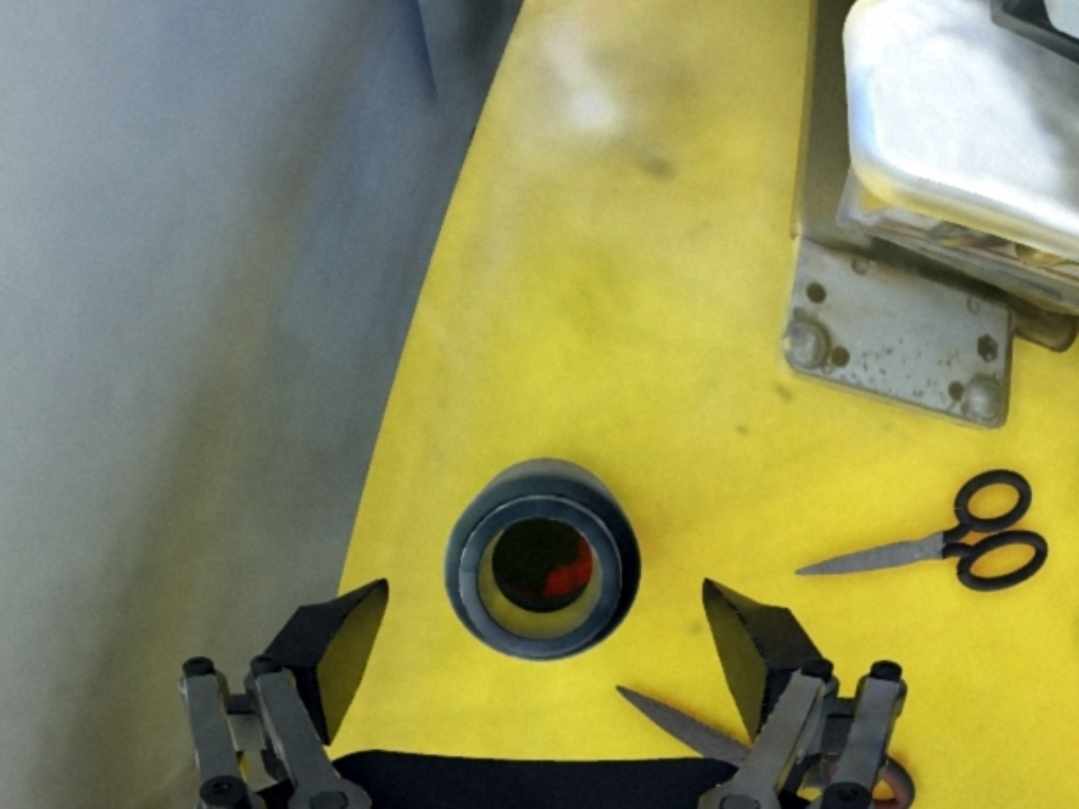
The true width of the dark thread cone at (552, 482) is 1.9 inches.
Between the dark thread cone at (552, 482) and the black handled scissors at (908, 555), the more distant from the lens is the black handled scissors.
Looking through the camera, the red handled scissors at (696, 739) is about 11.1 inches away.
